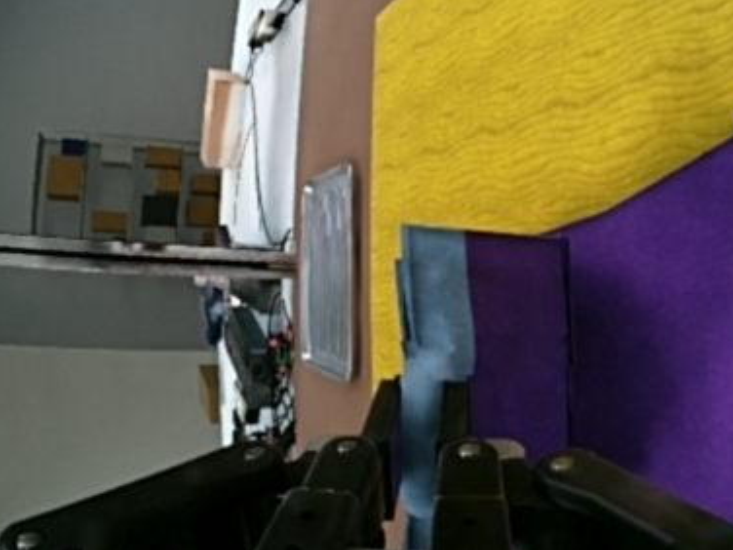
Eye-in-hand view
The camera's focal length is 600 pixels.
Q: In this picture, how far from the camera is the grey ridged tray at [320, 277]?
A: Roughly 80.1 centimeters.
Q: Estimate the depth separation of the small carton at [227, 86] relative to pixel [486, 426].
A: 116.5 centimeters.
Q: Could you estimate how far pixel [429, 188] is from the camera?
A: The depth is 38.2 centimeters.
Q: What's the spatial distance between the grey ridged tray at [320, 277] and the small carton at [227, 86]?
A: Roughly 75.1 centimeters in a straight line.
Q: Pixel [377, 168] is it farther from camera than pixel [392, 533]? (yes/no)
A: No.
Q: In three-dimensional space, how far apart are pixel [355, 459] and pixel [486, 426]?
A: Best guess: 7.9 centimeters.
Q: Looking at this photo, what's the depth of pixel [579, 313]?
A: That's 24.3 centimeters.
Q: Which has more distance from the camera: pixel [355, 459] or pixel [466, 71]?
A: That would be pixel [466, 71].
